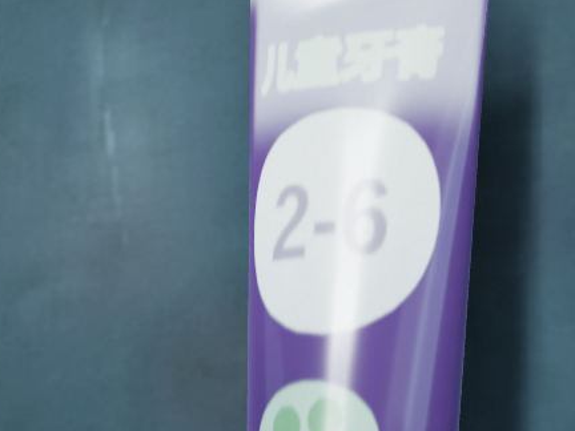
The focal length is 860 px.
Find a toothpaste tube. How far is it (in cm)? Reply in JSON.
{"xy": [390, 386], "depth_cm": 13.9}
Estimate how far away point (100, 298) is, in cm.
20.8
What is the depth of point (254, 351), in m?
0.15
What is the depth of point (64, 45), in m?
0.22
